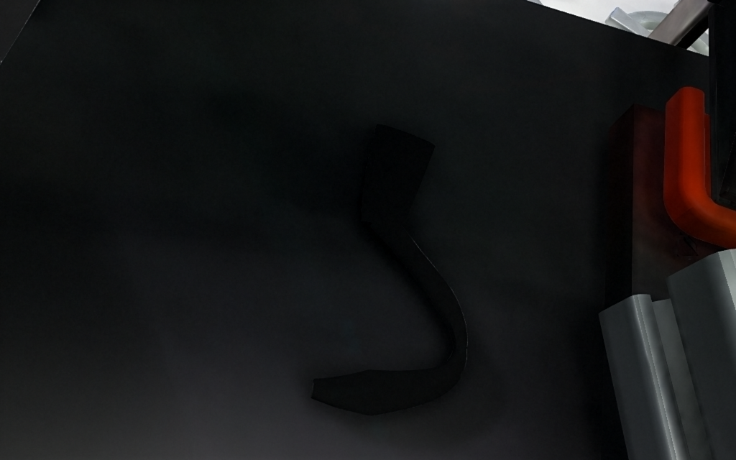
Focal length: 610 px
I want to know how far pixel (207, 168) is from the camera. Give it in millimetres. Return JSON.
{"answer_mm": 143}
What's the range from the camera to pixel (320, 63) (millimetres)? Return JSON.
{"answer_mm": 162}
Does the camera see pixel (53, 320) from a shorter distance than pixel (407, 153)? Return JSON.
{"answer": true}
